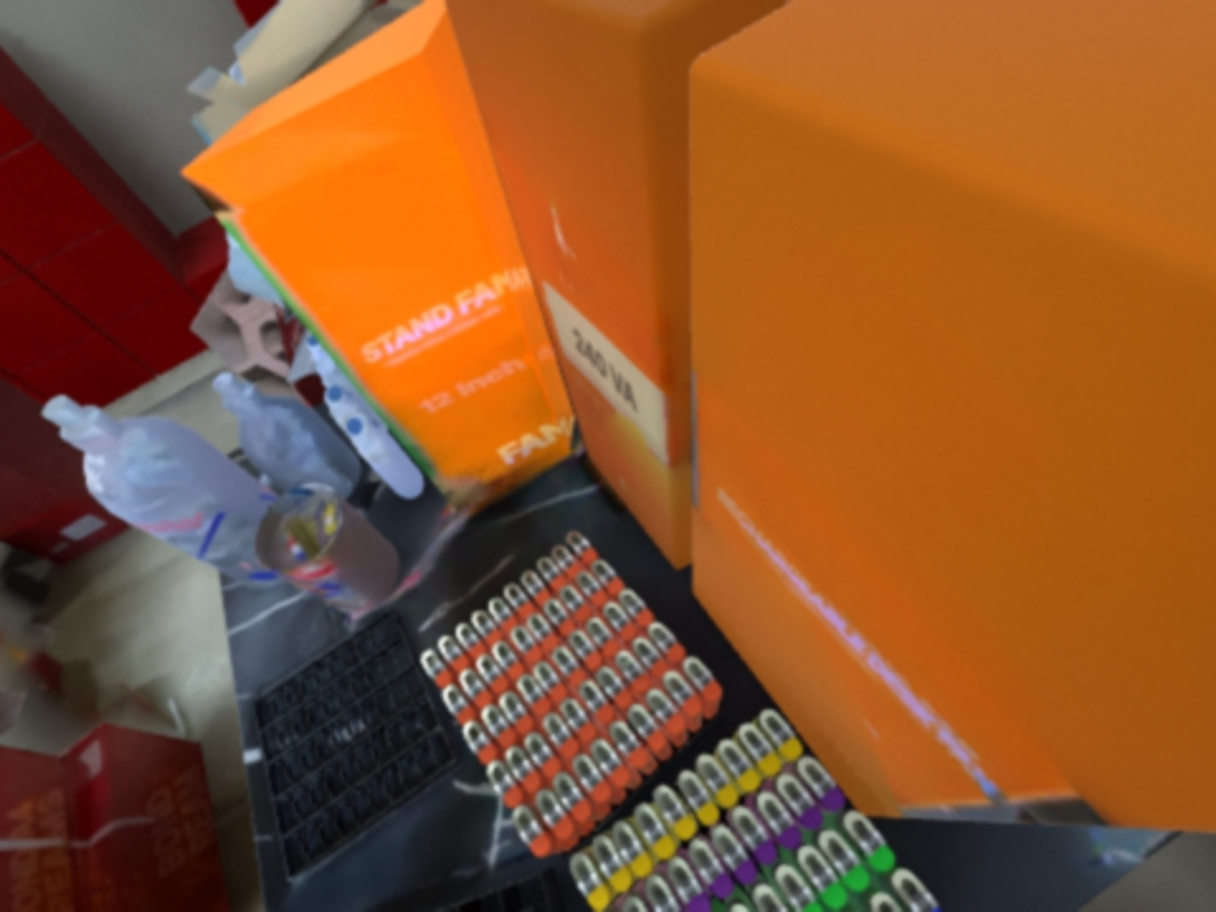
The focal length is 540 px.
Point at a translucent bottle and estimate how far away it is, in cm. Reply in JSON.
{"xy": [292, 434], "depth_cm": 42.3}
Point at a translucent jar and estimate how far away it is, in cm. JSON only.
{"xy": [328, 530], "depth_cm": 37.6}
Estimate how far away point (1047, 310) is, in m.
0.068
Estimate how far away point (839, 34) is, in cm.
9.1
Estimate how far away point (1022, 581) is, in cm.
9.6
